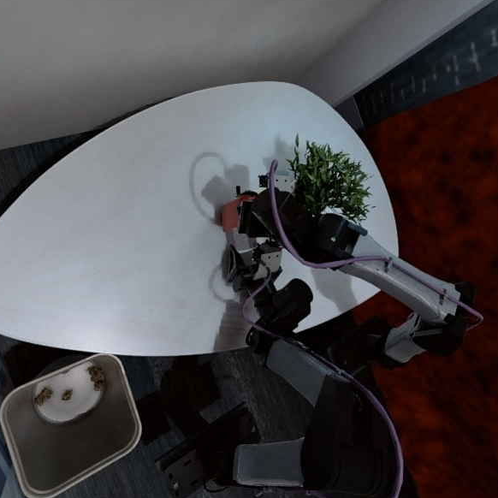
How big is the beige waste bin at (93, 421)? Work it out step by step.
Physical size ≈ 25.5 cm
Opposite edges: (50, 363), (88, 476)
Size in the image = √((88 - 50)² + (476 - 363)²) = 119 px
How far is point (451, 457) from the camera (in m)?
1.261
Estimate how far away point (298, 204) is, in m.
0.562
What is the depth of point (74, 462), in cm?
69.6
